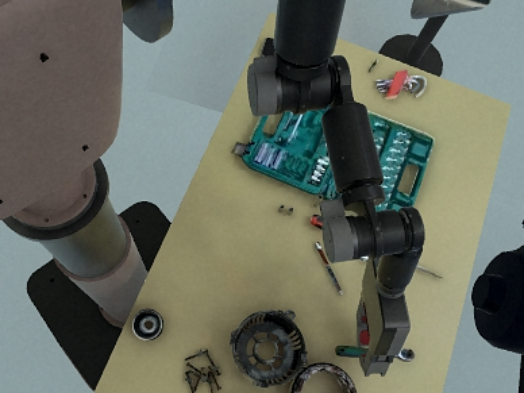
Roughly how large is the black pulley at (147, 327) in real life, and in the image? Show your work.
Physical size ≈ 6.1 cm
Edge pixels: (147, 309), (147, 340)
Size in pixels = 340 - 309 = 31 px
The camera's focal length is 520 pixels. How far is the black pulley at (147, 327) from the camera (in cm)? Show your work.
Depth = focal length · physical size / size in pixels = 520 · 6.1 / 31 = 102.3 cm
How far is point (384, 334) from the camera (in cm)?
78.8
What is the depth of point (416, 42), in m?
2.080
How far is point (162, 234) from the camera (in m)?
1.667
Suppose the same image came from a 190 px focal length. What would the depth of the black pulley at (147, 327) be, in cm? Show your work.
Depth = focal length · physical size / size in pixels = 190 · 6.1 / 31 = 37.4 cm
